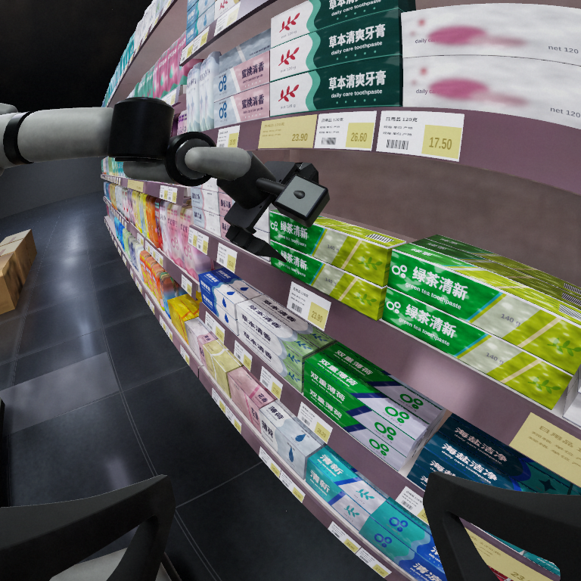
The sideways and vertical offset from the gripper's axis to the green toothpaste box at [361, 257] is 78 mm right and 95 mm up.
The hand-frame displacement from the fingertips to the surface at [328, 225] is 46 mm right, 138 mm up and 302 mm forward.
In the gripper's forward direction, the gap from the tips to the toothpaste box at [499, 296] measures 147 mm.
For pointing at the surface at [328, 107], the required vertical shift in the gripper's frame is up.
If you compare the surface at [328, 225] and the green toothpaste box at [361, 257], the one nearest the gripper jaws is the green toothpaste box at [361, 257].
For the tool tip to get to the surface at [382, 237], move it 103 mm right, 118 mm up and 258 mm forward.
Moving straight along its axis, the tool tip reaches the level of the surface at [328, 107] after 237 mm.
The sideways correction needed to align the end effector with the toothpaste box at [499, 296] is 184 mm right.
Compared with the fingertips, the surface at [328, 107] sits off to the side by 42 mm right.
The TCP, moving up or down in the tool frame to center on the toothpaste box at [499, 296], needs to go 56 mm up.
